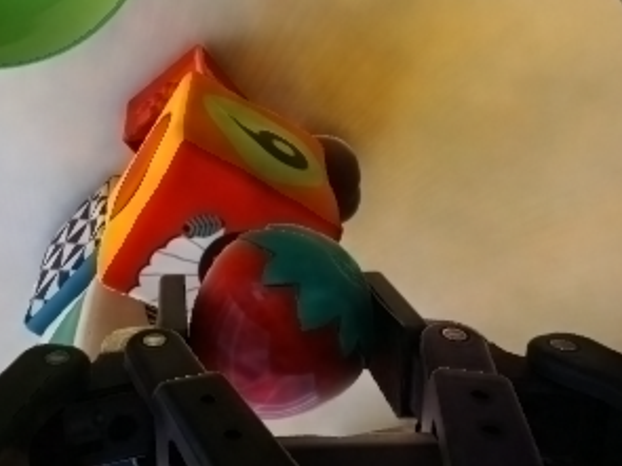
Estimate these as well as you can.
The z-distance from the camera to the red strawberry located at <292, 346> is 145 mm.
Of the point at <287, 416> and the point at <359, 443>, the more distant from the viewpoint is the point at <287, 416>.
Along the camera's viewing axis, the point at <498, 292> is 463 mm out.
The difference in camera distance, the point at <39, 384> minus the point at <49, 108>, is -230 mm.
